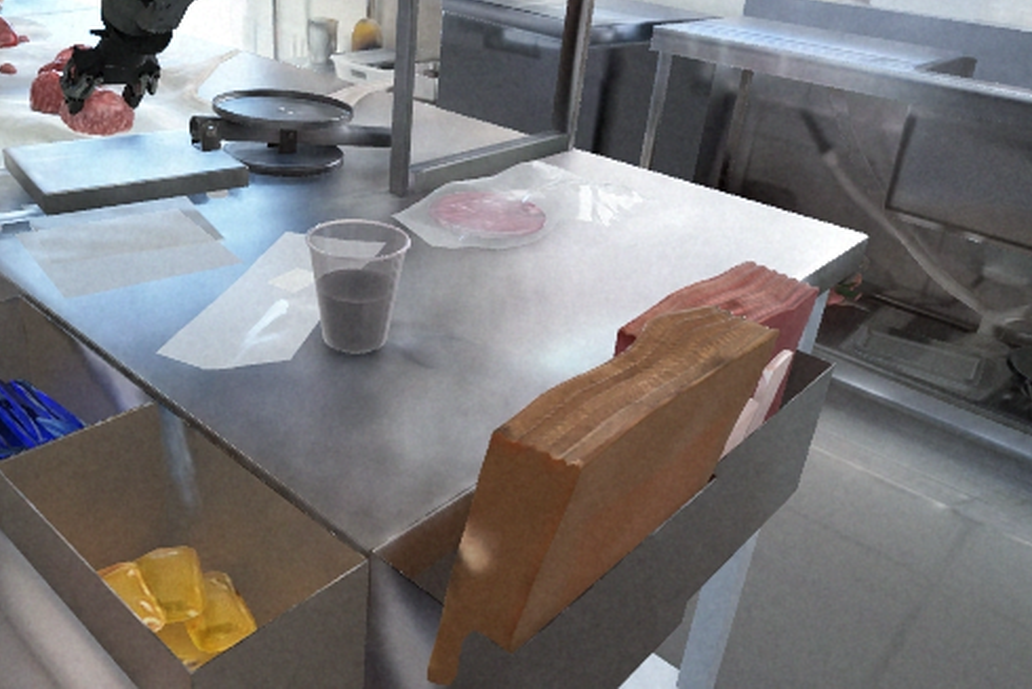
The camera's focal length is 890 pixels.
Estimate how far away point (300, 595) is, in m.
0.520
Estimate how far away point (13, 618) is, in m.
0.510
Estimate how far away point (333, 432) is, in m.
0.557
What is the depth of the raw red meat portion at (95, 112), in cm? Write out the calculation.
True size ≈ 8.5 cm
Edge pixels: (58, 112), (134, 112)
Size in pixels = 134 − 58 = 76 px
Depth = focal length × true size / size in pixels = 890 × 8.5 / 76 = 99.5 cm
